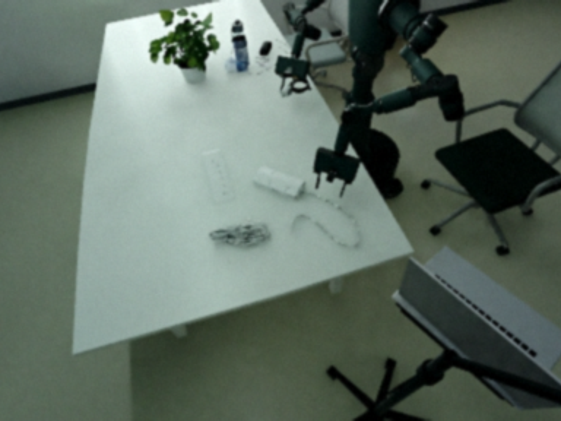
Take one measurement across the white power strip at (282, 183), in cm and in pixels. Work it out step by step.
Physical size ≈ 20.6 cm
Edge pixels: (255, 174), (300, 190)
Size in the image = √((300 - 255)² + (190 - 174)²) = 48 px
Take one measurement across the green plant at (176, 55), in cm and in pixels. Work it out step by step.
Physical size ≈ 38.0 cm
Edge pixels: (152, 62), (218, 43)
Size in the image = √((218 - 152)² + (62 - 43)²) = 69 px
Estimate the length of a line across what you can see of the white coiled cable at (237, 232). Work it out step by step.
Physical size ≈ 20.8 cm
Edge pixels: (212, 238), (267, 227)
Size in the image = √((267 - 212)² + (238 - 227)²) = 56 px
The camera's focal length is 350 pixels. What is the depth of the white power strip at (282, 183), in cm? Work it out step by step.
Distance = focal length · physical size / size in the image = 350 · 20.6 / 48 = 150.2 cm
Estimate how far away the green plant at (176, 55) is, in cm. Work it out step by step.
Distance = focal length · physical size / size in the image = 350 · 38.0 / 69 = 192.8 cm
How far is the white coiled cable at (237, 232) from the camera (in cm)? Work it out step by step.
Distance = focal length · physical size / size in the image = 350 · 20.8 / 56 = 130.0 cm
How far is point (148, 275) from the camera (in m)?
1.263
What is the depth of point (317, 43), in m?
2.346
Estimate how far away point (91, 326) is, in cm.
116.6
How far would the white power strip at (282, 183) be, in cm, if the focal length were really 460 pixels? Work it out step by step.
Distance = focal length · physical size / size in the image = 460 · 20.6 / 48 = 197.4 cm
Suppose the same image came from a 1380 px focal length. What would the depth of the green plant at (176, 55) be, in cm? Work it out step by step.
Distance = focal length · physical size / size in the image = 1380 · 38.0 / 69 = 760.0 cm
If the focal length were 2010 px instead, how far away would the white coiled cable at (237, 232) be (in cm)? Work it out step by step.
Distance = focal length · physical size / size in the image = 2010 · 20.8 / 56 = 746.6 cm
